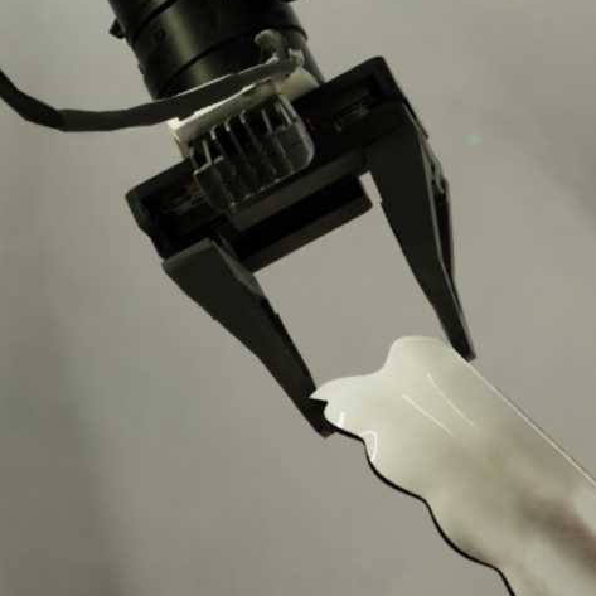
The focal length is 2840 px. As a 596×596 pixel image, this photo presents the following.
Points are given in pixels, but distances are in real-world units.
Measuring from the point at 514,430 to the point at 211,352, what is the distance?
382 millimetres

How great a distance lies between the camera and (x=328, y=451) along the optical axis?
1258mm

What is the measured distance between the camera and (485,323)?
1200 millimetres

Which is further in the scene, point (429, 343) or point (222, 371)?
point (222, 371)

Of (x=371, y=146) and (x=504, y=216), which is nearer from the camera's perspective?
(x=371, y=146)

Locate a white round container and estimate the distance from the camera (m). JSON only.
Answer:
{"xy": [548, 510], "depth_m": 0.905}

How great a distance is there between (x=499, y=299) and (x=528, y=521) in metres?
0.30

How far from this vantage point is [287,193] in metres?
0.97

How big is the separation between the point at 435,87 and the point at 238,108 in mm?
283

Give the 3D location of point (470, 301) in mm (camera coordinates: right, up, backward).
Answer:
(73, -2, -1201)

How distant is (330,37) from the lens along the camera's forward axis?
1.20 m

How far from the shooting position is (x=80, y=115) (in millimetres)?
862

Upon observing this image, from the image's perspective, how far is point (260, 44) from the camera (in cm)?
94.7

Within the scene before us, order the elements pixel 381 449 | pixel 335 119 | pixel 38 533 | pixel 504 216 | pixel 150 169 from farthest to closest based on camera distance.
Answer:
1. pixel 38 533
2. pixel 150 169
3. pixel 504 216
4. pixel 335 119
5. pixel 381 449

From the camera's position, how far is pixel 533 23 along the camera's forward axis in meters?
1.15

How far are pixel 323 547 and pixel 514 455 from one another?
379mm

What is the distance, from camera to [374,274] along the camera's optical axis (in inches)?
48.04

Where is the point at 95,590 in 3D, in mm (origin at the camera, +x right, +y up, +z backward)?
(-96, -139, -1345)
